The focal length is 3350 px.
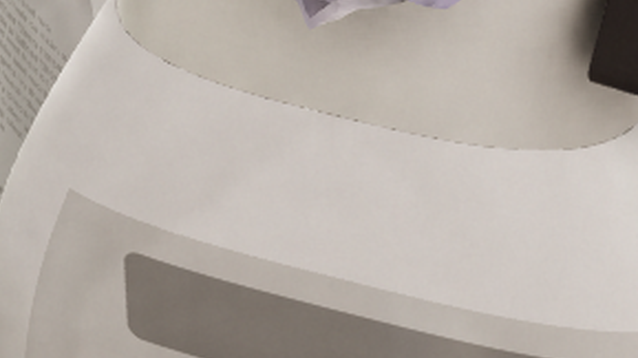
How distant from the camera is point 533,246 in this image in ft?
1.156

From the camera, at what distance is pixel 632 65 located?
0.331 meters

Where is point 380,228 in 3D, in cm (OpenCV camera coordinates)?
(0.7, 0.5, 35.7)

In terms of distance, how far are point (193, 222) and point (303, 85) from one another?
0.089 feet

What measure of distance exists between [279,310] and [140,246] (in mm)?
17

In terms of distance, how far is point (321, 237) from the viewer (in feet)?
1.185

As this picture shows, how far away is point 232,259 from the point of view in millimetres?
368

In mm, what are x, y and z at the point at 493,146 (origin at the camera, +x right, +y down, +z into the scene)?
(18, -3, 345)

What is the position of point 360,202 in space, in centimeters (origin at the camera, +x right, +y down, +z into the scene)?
(0.4, 0.2, 35.5)

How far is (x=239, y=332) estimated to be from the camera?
1.235 feet

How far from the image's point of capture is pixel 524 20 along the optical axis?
33.5 centimetres

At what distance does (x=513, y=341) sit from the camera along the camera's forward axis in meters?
0.362

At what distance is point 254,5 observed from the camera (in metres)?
0.344

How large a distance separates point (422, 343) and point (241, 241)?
2.3cm

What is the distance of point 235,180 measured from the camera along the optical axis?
0.360 metres
